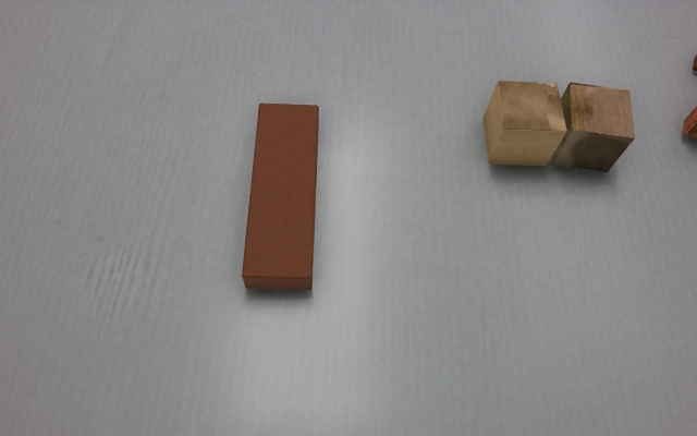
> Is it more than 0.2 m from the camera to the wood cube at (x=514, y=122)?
Yep
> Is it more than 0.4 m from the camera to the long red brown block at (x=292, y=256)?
Nope
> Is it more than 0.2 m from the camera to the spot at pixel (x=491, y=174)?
Yep
